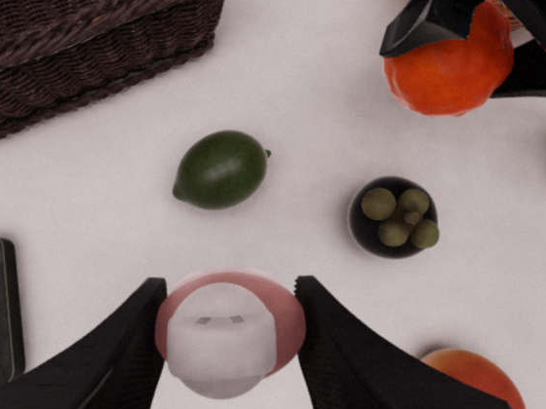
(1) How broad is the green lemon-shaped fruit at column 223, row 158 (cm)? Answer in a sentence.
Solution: The span of the green lemon-shaped fruit at column 223, row 158 from edge to edge is 6.1 centimetres.
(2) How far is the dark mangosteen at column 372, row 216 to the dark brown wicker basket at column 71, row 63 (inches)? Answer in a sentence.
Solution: A string stretched from the dark mangosteen at column 372, row 216 to the dark brown wicker basket at column 71, row 63 would measure 9.5 inches.
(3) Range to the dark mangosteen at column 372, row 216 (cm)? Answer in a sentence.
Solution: From where the picture was taken, the dark mangosteen at column 372, row 216 is about 23.8 centimetres away.
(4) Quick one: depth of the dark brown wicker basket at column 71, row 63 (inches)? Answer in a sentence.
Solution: From the lens, the dark brown wicker basket at column 71, row 63 is about 9.9 inches away.
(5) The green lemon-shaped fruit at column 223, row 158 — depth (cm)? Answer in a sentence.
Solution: The estimated depth of the green lemon-shaped fruit at column 223, row 158 from the camera is 24.0 centimetres.
